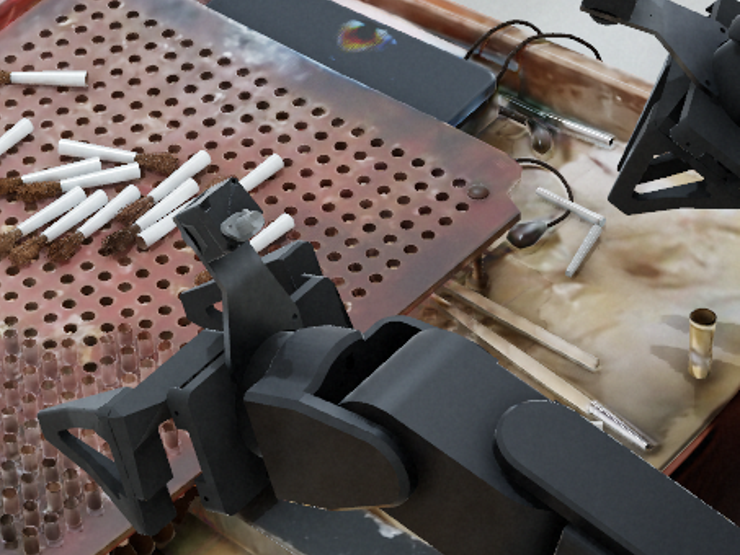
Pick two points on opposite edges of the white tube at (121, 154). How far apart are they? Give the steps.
Actual size ≈ 6.5 cm
Edges: (59, 143), (177, 164)
Size in pixels = √((177 − 59)² + (164 − 143)²) = 120 px
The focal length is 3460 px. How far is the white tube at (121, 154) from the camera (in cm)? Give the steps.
Depth = focal length × actual size / size in pixels = 3460 × 6.5 / 120 = 187.4 cm
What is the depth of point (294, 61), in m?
1.889
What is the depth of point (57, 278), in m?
1.769
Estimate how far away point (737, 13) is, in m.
1.721
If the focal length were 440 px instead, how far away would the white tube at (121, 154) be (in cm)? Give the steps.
Depth = focal length × actual size / size in pixels = 440 × 6.5 / 120 = 23.8 cm
